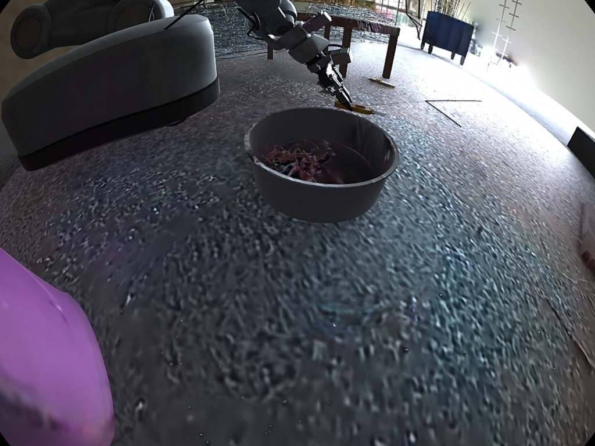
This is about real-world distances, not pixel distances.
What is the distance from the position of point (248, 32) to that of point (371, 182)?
44.3 cm

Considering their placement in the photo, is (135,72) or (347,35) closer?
(135,72)

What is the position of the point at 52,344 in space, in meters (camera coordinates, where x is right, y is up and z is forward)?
(-0.230, -0.114, 0.134)

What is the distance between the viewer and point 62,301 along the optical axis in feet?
0.652

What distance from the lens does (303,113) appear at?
42.7 centimetres

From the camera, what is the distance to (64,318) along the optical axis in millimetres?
178

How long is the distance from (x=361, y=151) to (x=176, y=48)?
15.76 inches

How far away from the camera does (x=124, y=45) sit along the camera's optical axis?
0.948 feet

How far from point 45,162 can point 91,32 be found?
1.098 feet

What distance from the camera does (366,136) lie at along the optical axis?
0.415m

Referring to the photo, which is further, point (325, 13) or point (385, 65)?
point (385, 65)

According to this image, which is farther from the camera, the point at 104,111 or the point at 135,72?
the point at 104,111

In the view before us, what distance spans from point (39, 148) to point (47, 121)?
0.247ft

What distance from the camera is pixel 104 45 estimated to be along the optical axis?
0.907ft

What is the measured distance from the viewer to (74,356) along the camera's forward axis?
0.156 m

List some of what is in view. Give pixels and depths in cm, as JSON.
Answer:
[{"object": "low bench", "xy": [390, 29], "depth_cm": 69.2}]

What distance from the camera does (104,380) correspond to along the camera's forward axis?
17.9 cm

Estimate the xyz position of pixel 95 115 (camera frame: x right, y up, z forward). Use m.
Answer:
(-0.401, 0.212, 0.350)
